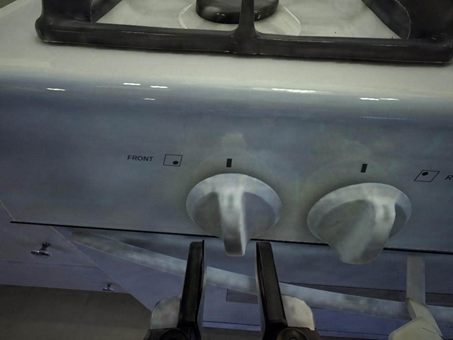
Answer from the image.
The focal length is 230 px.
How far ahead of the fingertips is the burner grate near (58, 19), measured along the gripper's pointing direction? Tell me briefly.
Approx. 94 mm.
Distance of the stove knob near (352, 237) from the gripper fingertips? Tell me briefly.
About 71 mm straight-line.
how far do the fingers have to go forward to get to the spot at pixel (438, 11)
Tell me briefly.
About 88 mm.
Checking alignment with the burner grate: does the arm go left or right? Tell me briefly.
Going by the photo, left.
